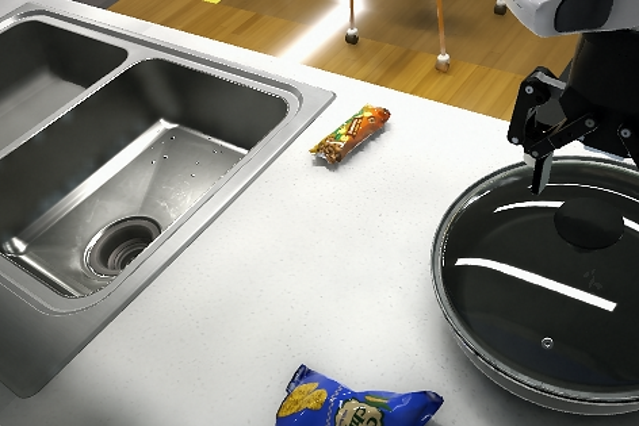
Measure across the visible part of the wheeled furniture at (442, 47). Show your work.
Actual size ≈ 24.8 cm
Endpoints: (442, 7), (442, 71)
Apparent size = 71 - 7 = 64 px
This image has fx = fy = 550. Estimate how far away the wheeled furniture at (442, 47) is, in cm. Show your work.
Depth = focal length × actual size / apparent size = 550 × 24.8 / 64 = 213.1 cm
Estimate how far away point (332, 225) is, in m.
0.66
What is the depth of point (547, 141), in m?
0.42
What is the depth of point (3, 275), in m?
0.68
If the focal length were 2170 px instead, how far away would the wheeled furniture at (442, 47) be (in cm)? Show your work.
Depth = focal length × actual size / apparent size = 2170 × 24.8 / 64 = 840.9 cm
